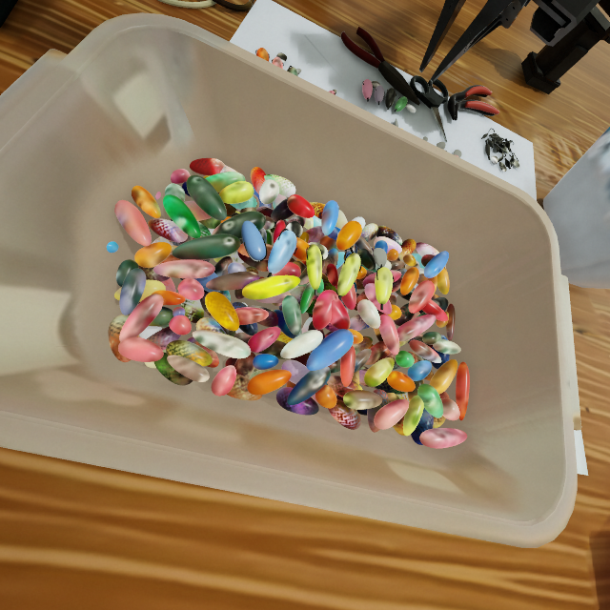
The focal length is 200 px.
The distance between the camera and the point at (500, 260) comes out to 16.3 cm.
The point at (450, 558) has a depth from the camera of 16.4 cm.
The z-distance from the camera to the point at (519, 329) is 13.8 cm.
